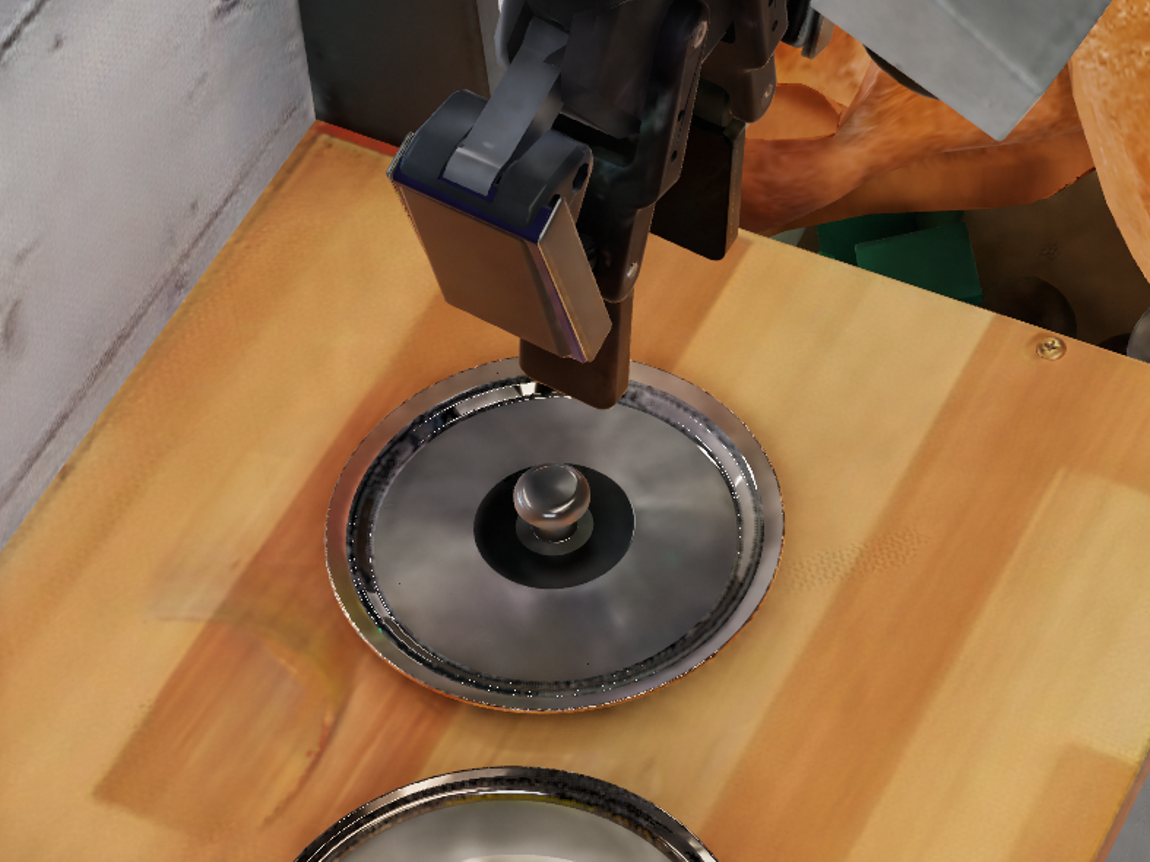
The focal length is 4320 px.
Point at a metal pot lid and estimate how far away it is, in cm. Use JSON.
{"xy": [618, 598], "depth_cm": 93.1}
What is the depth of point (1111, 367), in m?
0.976
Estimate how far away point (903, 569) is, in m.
0.940
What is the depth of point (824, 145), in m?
1.013
